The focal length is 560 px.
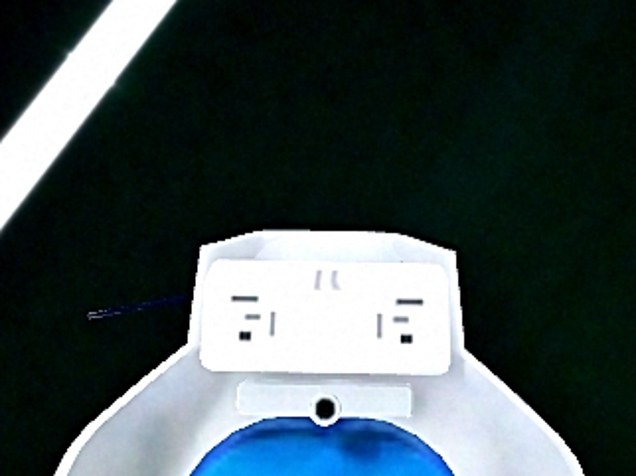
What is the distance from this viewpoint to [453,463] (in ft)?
0.343

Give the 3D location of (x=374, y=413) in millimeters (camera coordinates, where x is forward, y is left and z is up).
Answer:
(102, -11, -31)

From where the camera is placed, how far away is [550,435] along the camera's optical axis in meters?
0.088

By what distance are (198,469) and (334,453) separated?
2.5 centimetres

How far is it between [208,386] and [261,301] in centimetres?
2.3

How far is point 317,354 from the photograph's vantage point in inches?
3.63

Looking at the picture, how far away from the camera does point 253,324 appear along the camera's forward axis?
9.4 cm

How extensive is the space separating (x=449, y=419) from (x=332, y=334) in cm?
3.1

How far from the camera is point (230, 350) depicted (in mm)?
94

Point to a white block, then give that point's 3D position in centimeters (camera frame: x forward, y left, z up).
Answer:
(356, 315), at (9.3, -0.7, -1.3)

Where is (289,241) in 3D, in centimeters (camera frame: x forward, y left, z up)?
(10.7, 0.5, -0.1)

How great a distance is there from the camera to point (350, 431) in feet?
0.347

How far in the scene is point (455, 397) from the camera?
10.3cm

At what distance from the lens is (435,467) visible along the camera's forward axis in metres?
0.104
